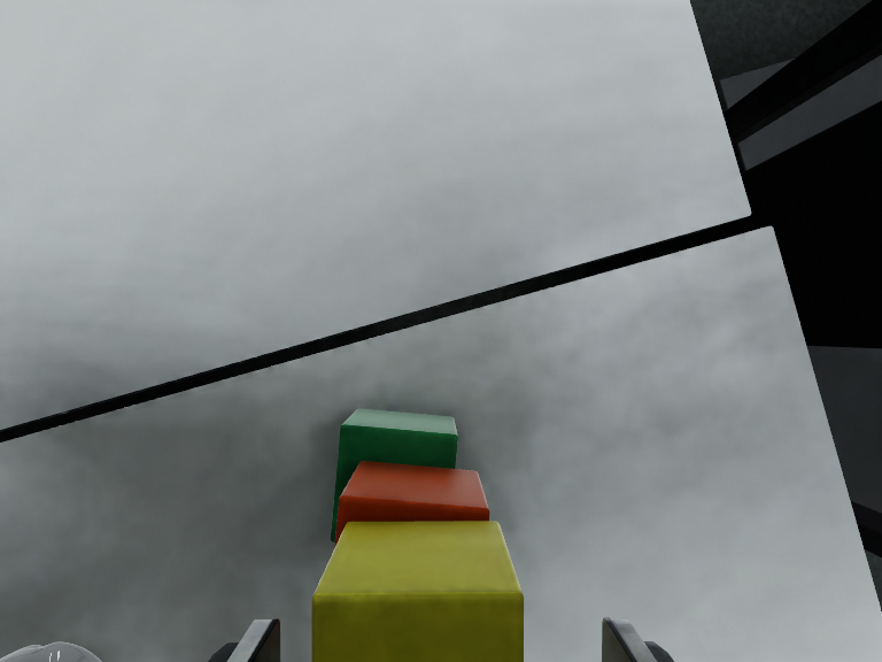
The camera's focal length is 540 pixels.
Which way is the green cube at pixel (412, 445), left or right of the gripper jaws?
left

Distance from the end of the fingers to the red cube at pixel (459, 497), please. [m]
0.042 metres

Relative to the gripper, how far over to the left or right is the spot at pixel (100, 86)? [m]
left 0.173 metres

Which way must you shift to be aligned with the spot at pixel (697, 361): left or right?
right

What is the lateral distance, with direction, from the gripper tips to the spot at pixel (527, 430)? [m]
right 0.044 metres

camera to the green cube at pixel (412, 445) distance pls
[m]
0.224 metres

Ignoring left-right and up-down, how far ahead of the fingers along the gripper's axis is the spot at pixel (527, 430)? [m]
0.118 metres

